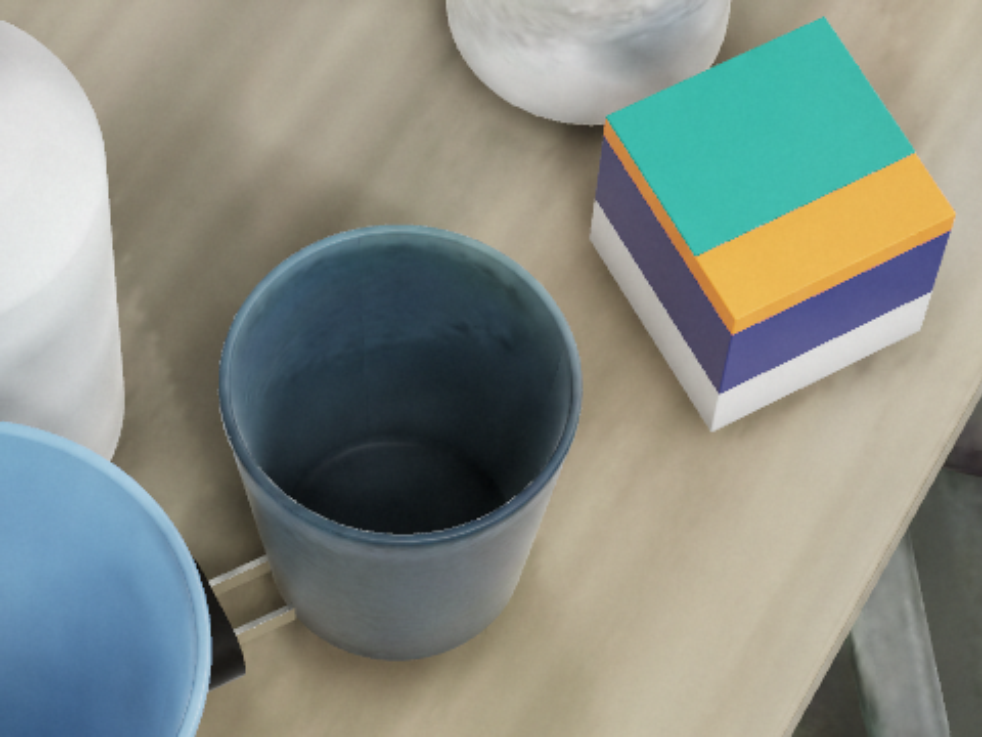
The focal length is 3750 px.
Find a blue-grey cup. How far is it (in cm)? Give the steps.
Location: (389, 523)
Edges: (245, 490), (582, 380)
Size in the image = √((582 − 245)² + (490 − 380)²) = 354 px
Physical size ≈ 7.1 cm
Depth = focal length × physical size / size in the image = 3750 × 7.1 / 354 = 75.2 cm
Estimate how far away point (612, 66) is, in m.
0.853
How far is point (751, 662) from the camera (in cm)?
82.0
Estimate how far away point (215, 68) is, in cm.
87.7
